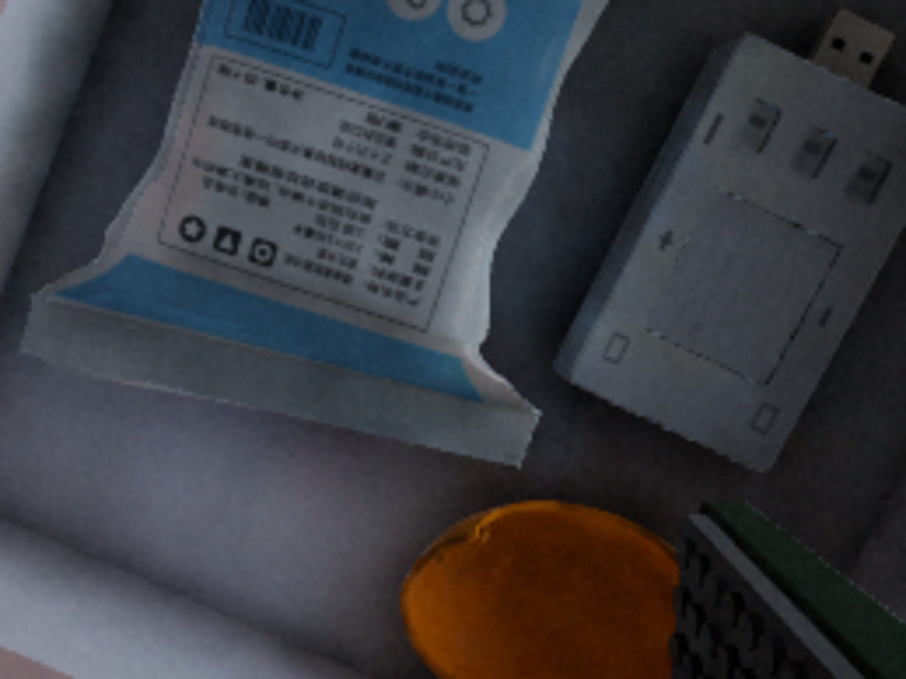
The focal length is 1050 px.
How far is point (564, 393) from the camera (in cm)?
22.5
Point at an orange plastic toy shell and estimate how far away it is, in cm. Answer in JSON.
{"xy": [526, 621], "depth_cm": 22.9}
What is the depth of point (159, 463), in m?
0.232
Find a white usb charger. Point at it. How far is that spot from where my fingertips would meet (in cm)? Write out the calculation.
Where the fingertips would meet: pixel (266, 564), depth ≈ 12.0 cm
White usb charger: pixel (781, 257), depth ≈ 20.0 cm
Ahead = object depth − fingertip depth = 20.0 − 12.0 = 8.0 cm
Right of the fingertips ≈ 9.3 cm
Down from the fingertips ≈ -4.4 cm
Straight-line distance = √(ahead² + right² + down²) = √(8.0² + 9.3² + (-4.4)²) = 13.0 cm
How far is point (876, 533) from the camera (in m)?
0.224
